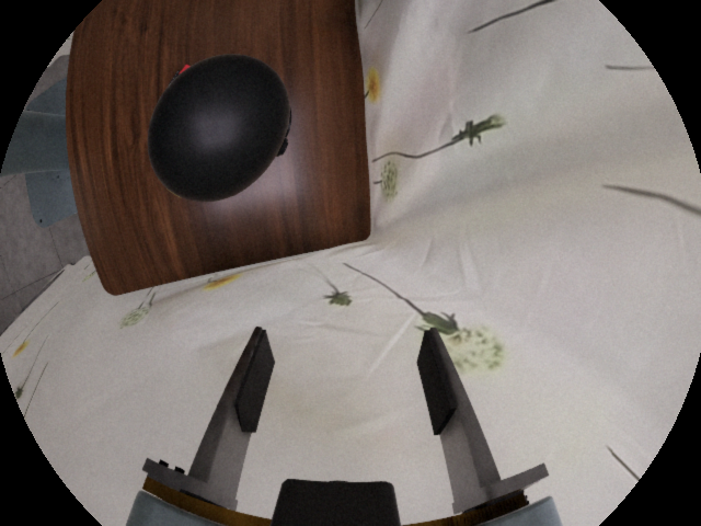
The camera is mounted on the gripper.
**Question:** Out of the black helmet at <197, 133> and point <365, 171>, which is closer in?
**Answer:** the black helmet at <197, 133>

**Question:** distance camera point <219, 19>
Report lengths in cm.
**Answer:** 24.0 cm

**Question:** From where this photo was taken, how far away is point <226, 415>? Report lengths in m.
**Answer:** 0.079 m

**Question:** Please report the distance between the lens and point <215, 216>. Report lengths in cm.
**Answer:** 38.8 cm

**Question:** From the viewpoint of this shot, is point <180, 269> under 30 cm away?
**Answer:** no

